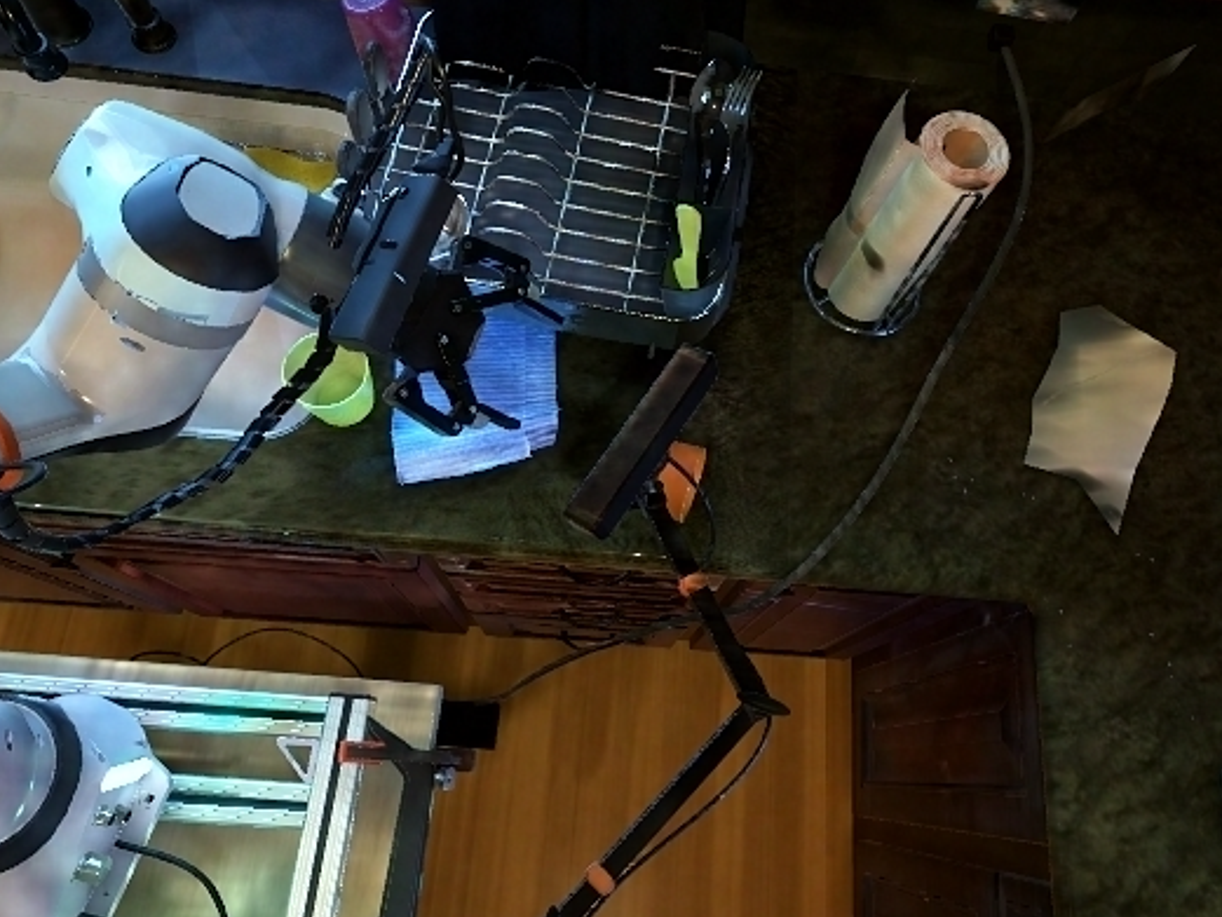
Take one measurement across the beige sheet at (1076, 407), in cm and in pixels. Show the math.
Actual span ≈ 13.1 cm
Edge pixels: (1036, 393), (1151, 434)
Apparent span = √((1151 − 1036)² + (434 − 393)²) = 122 px
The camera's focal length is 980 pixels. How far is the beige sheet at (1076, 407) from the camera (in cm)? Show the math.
Distance from the camera = focal length × actual span / apparent span = 980 × 13.1 / 122 = 105.2 cm
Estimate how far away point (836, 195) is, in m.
1.143
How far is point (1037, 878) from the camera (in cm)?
102.9
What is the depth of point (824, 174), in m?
1.152
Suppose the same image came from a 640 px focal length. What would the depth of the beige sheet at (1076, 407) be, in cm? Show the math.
Distance from the camera = focal length × actual span / apparent span = 640 × 13.1 / 122 = 68.7 cm
